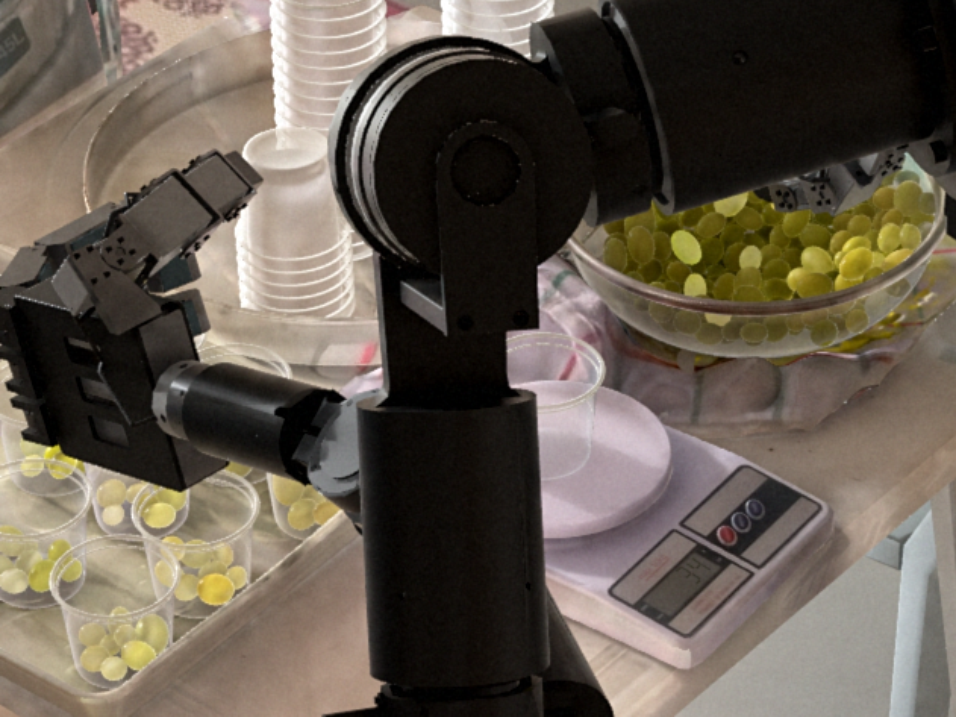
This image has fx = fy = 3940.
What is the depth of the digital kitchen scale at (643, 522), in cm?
238.0
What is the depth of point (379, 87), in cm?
169.0
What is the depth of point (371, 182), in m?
1.626
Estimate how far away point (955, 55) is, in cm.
167.9
